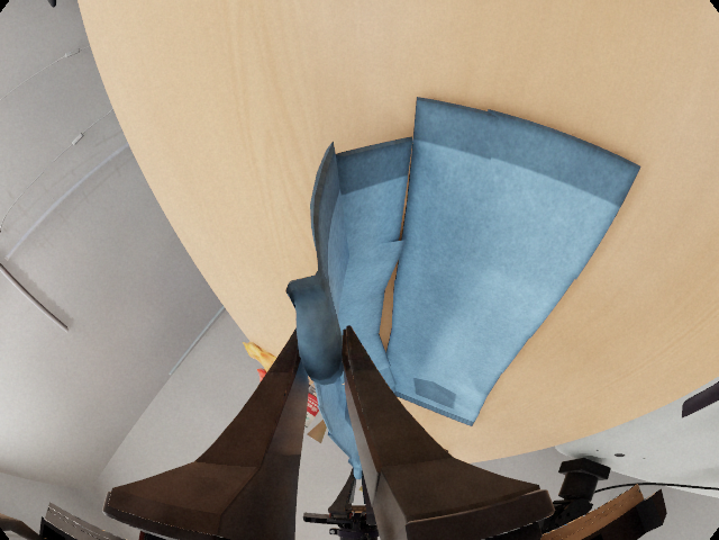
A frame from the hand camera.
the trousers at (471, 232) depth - 6.9 in
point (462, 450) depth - 24.7 in
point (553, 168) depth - 4.7 in
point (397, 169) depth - 6.3 in
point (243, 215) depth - 13.0 in
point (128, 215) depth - 54.2 in
